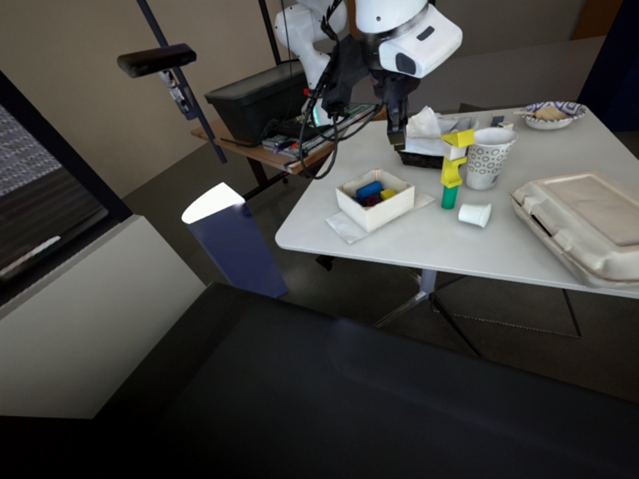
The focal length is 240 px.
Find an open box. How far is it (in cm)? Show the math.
Pixel: (369, 216)
Opposite edges: (345, 213), (407, 182)
Size in pixels = √((407 − 345)² + (213 − 182)²) = 69 px
Physical size ≈ 15.9 cm
Depth = focal length × physical size ÷ size in pixels = 240 × 15.9 ÷ 69 = 55.3 cm
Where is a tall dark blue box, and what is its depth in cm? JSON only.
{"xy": [234, 229], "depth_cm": 100.4}
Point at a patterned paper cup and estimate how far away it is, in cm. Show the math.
Pixel: (479, 161)
Opposite edges: (468, 147), (503, 165)
Size in pixels = √((503 − 468)² + (165 − 147)²) = 39 px
Physical size ≈ 8.2 cm
Depth = focal length × physical size ÷ size in pixels = 240 × 8.2 ÷ 39 = 50.5 cm
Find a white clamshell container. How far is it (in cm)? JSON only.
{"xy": [588, 244], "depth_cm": 34.0}
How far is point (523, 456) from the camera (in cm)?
42.9
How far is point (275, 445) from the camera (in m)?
0.511
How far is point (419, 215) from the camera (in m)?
0.554
